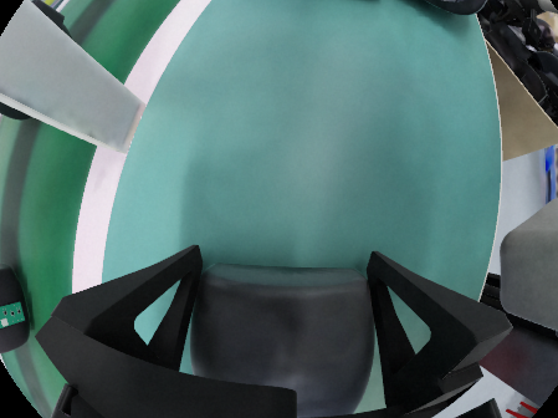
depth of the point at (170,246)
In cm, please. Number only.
13.6
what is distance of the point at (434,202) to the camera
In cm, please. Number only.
13.1
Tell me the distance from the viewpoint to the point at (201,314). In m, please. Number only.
0.096
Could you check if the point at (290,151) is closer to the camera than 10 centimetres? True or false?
false
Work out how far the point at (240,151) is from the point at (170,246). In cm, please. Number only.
7.7
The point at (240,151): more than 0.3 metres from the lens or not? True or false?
false
